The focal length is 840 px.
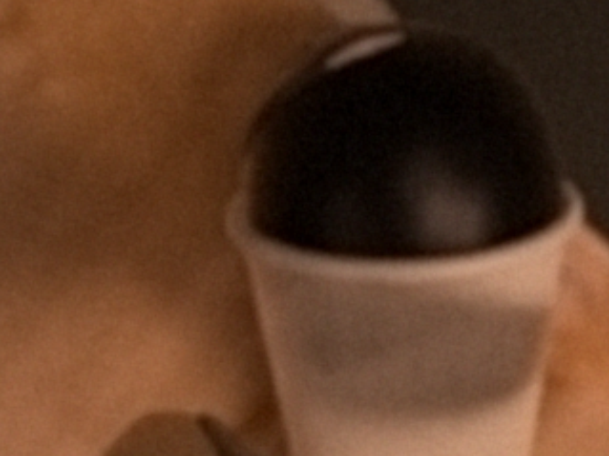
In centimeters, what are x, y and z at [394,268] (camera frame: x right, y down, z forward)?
(2.0, 0.9, 18.4)

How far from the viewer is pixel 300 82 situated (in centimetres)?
20.1

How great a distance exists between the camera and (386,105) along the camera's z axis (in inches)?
7.39

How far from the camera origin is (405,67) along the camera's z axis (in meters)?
0.19

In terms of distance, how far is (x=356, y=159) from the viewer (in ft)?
0.61

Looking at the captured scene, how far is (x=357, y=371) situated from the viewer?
0.20 m

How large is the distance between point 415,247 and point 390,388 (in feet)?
0.13

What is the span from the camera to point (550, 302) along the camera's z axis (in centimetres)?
21.4

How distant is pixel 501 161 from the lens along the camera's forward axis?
0.19 meters

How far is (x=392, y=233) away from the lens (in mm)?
186

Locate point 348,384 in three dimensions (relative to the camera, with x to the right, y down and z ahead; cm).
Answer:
(1.2, 3.9, 20.6)
